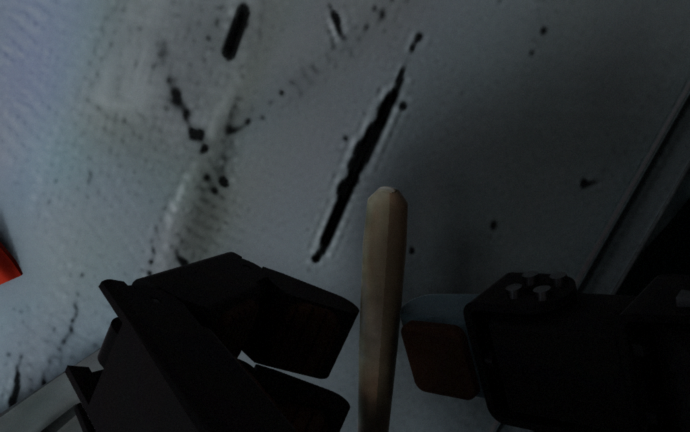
**Question:** What is the depth value of the spot at (400, 399)? (in inches) Answer in a sentence.
**Answer:** The camera is 10.0 inches from the spot at (400, 399).

**Question:** Tell me whether the spot at (602, 190) is closer to the camera than the spot at (646, 248). Reply YES or NO.
**Answer:** YES

**Question:** Is the spot at (152, 78) farther from the camera than the spot at (531, 406)? Reply YES or NO.
**Answer:** YES

**Question:** what is distance of the spot at (471, 251) to the camera
(in inches) Tell me briefly.
**Answer:** Maybe 9.2 inches.

**Question:** What's the distance to the spot at (556, 202) from the camera position? (in inches) Tell me briefly.
**Answer:** Around 8.9 inches.

